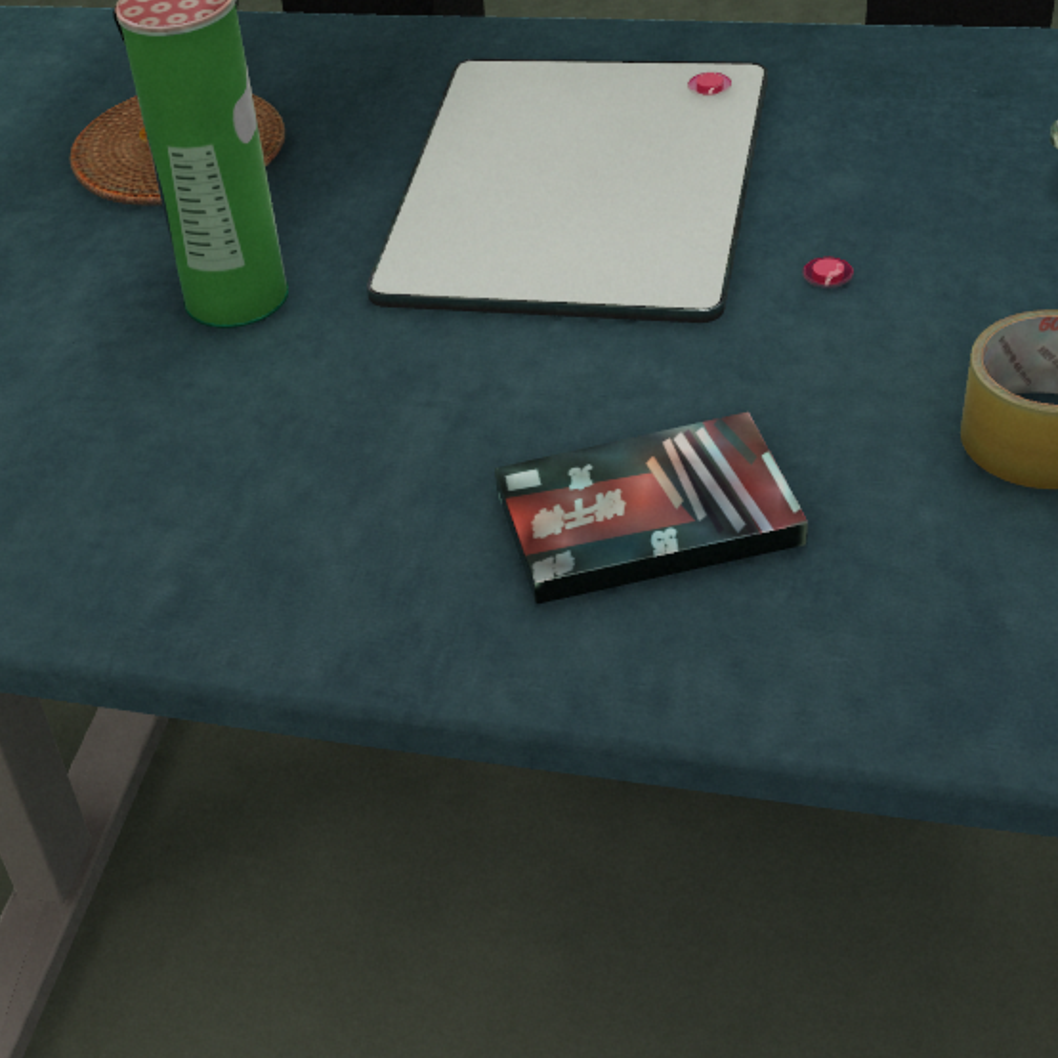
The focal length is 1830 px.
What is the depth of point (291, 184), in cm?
128.3
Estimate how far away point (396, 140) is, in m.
1.308
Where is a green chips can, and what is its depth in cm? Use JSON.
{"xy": [176, 102], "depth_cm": 105.9}
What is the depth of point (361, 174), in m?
1.281
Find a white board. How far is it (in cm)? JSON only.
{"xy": [507, 157], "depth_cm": 125.8}
